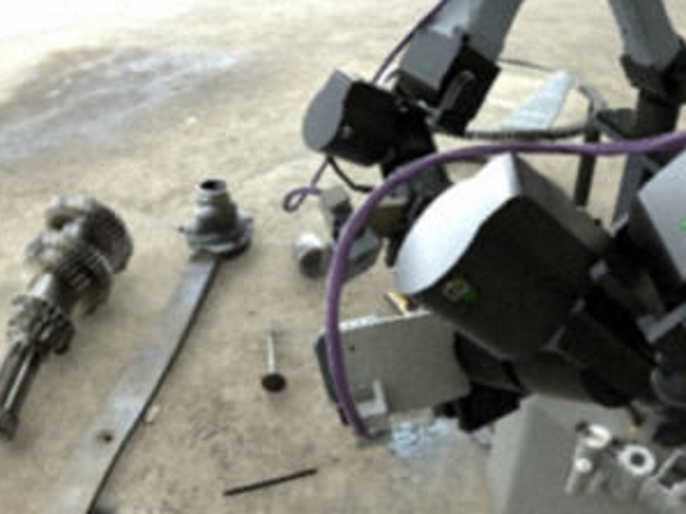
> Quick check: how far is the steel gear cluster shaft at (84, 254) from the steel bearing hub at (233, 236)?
approximately 27.7 cm
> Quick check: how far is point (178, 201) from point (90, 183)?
approximately 27.4 cm
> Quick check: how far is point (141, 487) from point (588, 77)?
approximately 186.0 cm
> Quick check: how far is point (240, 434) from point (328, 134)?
approximately 46.5 cm
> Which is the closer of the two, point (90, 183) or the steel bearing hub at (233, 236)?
the steel bearing hub at (233, 236)
